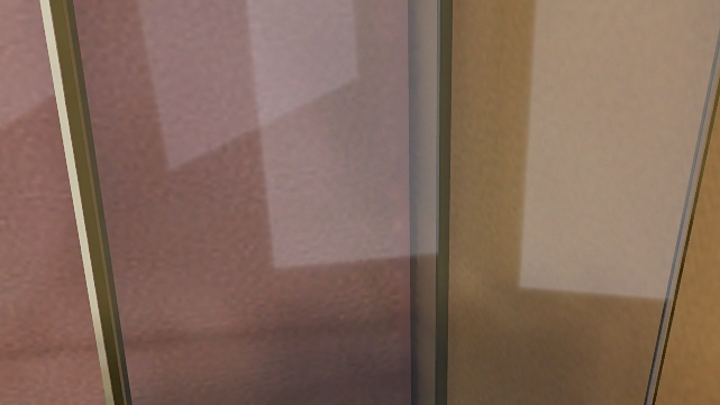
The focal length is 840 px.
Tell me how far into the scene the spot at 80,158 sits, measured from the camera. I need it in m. 0.073 meters
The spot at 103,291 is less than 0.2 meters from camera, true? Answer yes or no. yes
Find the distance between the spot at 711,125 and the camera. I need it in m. 0.068 meters
